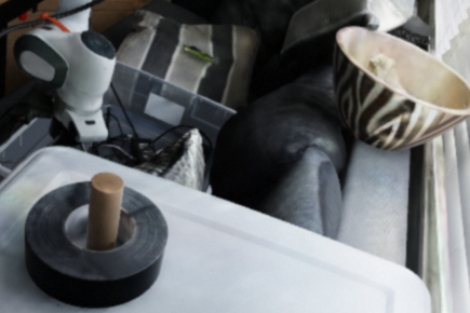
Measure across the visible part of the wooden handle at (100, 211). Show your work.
Actual size: about 3.3 cm
Edge pixels: (88, 210), (119, 213)
Size in the image = sqrt((119 - 88)^2 + (213 - 210)^2) = 31 px
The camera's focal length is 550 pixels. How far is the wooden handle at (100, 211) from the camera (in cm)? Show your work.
Depth = focal length * actual size / size in the image = 550 * 3.3 / 31 = 58.5 cm
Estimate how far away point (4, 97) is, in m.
1.404
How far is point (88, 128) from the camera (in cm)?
107.6
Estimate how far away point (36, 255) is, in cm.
57.3
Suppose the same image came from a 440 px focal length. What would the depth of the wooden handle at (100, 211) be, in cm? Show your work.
Depth = focal length * actual size / size in the image = 440 * 3.3 / 31 = 46.8 cm
